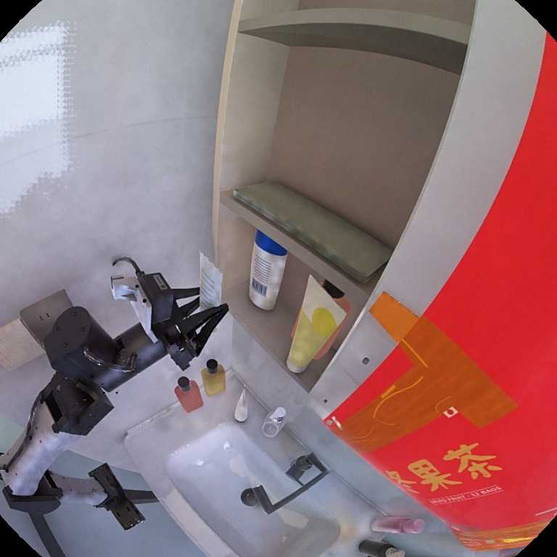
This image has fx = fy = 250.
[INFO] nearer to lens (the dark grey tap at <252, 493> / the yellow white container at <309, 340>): the yellow white container
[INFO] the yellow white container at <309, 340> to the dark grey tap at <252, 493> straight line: 0.43 m
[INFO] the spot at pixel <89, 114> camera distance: 0.18 m
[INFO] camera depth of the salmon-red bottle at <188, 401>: 0.64 m
